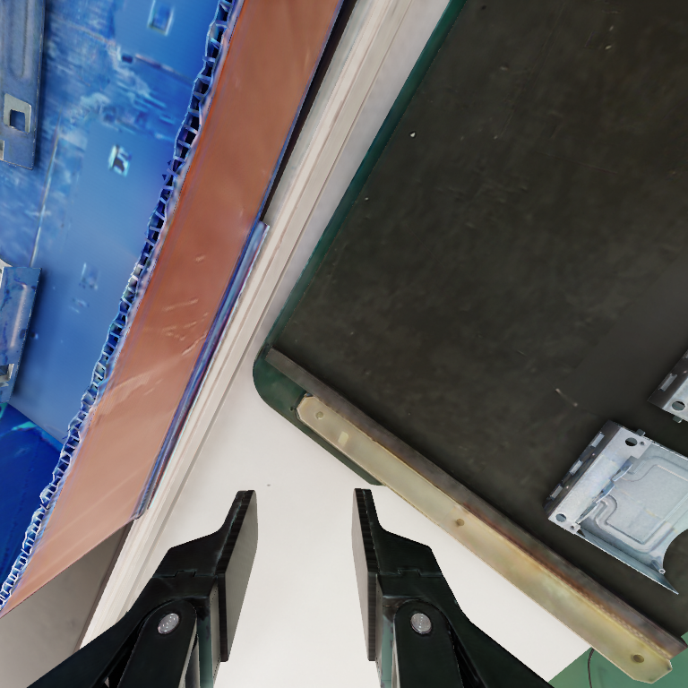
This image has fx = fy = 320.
### How should I move, left or right, to get my gripper in line with the surface at <248, 141>?
left

### Give the lateral move that would center the gripper on the surface at <377, 190>. Measure in centimetres.
6.8 centimeters to the right

### Going 10 centimeters along the direction the fingers point: short of the surface at <377, 190> still? Yes or no?
yes

### What's the approach-axis offset to the surface at <248, 141> from the fingertips? Measure in centimetres.
2.1 centimeters

### In the end effector's frame, where vertically is the surface at <377, 190> compared with the gripper's line of pointing? Measure in centimetres.
19.8 centimeters up

